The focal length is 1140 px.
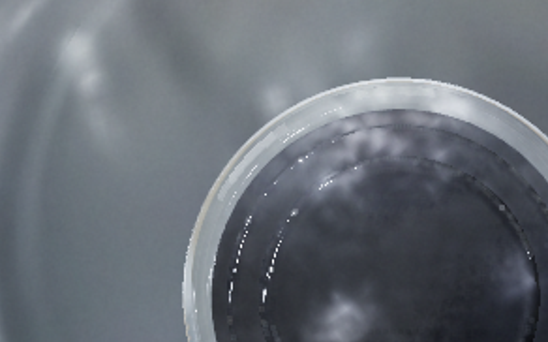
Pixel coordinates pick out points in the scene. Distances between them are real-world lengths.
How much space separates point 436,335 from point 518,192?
12mm

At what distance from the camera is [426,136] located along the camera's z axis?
3.12 inches

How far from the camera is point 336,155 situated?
8.0cm

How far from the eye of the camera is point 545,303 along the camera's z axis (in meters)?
0.08

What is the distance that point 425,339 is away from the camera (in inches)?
3.15

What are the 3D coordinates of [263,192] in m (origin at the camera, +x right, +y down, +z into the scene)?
(-0.001, 0.002, 0.080)

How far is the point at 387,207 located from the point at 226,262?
0.039ft

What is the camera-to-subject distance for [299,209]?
8.1 cm

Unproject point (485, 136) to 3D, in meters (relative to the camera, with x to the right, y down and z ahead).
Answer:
(0.015, -0.002, 0.078)

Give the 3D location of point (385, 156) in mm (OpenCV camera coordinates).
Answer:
(8, -1, 80)

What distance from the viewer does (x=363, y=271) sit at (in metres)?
0.08

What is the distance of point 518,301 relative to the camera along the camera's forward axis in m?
0.08

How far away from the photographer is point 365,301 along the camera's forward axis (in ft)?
0.26

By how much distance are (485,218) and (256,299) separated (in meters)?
0.02

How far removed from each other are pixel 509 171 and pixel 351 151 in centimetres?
1.1

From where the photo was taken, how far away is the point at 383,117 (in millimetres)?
79
